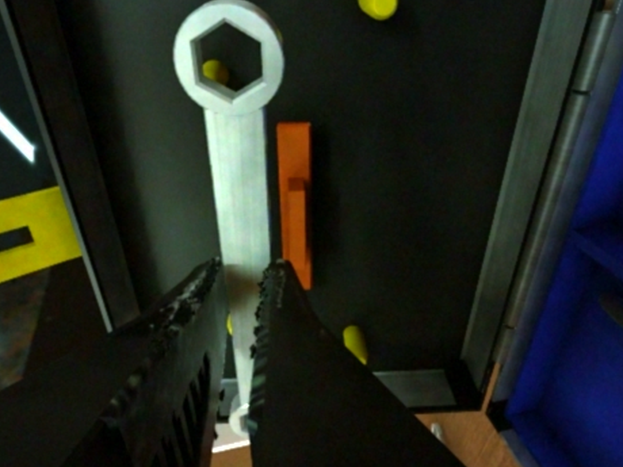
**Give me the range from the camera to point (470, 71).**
About 159 mm.

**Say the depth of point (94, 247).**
About 168 mm from the camera.

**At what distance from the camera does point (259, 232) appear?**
Maybe 96 mm.

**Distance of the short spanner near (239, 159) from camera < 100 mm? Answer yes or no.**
yes

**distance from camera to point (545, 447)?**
206 mm from the camera.

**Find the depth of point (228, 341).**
The depth is 223 mm.

